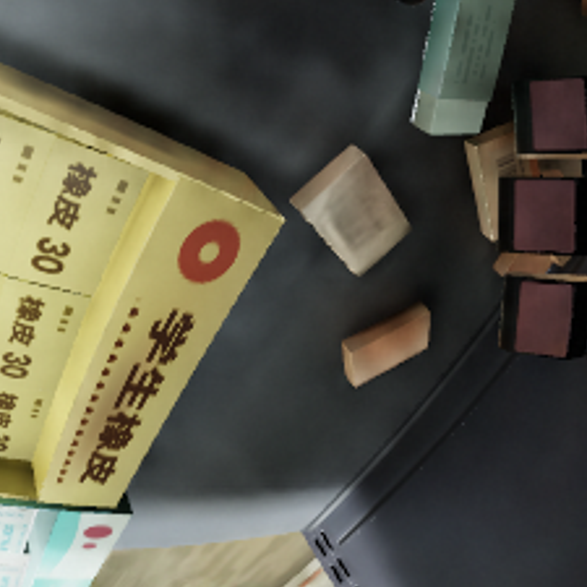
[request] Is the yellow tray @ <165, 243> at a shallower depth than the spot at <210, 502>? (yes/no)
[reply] yes
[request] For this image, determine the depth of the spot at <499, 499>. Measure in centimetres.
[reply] 23.6 cm from the camera.
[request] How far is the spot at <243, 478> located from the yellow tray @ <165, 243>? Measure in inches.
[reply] About 6.8 in, straight-line.
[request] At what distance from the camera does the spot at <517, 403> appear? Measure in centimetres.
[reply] The spot at <517, 403> sits about 24.1 cm away.
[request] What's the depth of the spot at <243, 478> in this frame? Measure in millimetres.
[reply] Depth: 239 mm.
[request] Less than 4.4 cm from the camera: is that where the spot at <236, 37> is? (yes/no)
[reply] no
